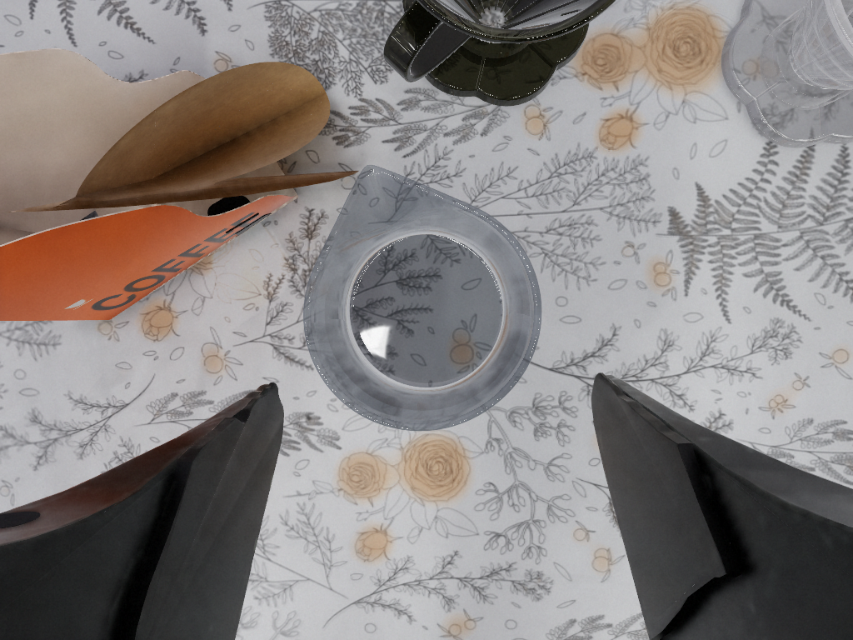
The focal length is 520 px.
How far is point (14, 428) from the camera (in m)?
0.293
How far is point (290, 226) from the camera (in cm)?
28.7
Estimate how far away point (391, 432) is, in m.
0.290
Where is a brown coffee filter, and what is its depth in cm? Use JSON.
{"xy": [226, 191], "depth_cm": 22.2}
